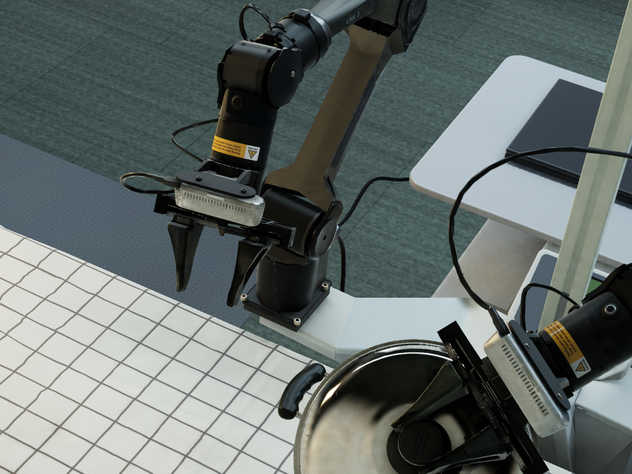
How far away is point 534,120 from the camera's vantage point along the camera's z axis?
175.5 centimetres

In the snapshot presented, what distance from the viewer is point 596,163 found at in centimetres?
123.9

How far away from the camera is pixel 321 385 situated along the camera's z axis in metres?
1.082

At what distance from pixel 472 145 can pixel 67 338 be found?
64.7cm

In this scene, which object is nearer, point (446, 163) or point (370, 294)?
point (446, 163)

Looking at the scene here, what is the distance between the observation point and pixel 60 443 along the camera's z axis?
132.2 centimetres

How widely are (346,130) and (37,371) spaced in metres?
0.457

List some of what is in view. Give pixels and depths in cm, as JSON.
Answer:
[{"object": "silver pot", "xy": [314, 374], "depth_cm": 122.6}]

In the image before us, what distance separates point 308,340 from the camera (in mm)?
1481

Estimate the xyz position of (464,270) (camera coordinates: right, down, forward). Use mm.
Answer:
(214, 48, 1721)

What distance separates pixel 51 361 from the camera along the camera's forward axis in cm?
141.5

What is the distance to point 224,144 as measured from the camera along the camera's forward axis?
1.177m

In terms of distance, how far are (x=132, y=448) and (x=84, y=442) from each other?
0.175 feet

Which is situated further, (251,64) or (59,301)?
(59,301)

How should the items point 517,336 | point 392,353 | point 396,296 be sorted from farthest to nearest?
point 396,296, point 392,353, point 517,336

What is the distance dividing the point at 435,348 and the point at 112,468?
0.432m

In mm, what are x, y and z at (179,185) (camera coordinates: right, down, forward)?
(-129, -48, 1135)

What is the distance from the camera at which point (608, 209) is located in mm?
1263
